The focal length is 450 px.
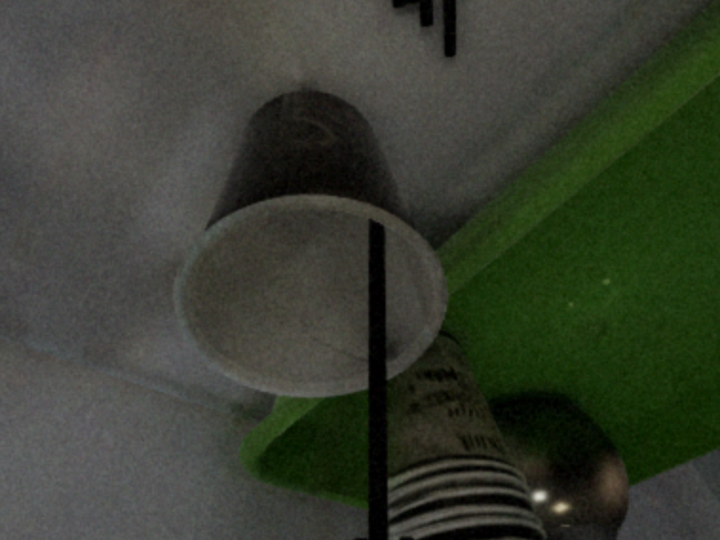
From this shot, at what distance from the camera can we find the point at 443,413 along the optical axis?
19.4 cm

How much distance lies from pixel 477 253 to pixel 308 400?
4.25 inches

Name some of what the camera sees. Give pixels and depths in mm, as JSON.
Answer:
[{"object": "paper cup", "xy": [306, 225], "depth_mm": 196}]

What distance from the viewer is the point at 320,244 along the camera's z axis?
19.3cm

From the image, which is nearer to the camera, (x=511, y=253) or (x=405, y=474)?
(x=405, y=474)

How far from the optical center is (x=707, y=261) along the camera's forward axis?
9.16 inches

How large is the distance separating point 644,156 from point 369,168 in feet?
0.447

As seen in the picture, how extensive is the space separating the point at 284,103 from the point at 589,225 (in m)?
0.147

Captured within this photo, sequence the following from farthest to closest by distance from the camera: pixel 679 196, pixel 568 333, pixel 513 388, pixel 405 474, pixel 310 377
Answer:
pixel 513 388
pixel 568 333
pixel 679 196
pixel 405 474
pixel 310 377

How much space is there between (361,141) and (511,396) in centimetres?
22.3

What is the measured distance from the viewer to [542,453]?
248mm

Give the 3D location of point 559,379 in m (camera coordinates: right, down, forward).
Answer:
(0.135, 0.074, 0.288)

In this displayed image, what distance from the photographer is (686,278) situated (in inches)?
9.42

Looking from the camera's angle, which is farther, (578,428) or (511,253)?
(578,428)

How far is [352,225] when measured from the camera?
0.641 feet

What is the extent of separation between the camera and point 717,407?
0.970 ft

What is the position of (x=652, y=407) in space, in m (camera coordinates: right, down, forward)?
(0.224, 0.105, 0.321)

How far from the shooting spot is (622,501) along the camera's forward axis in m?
0.247
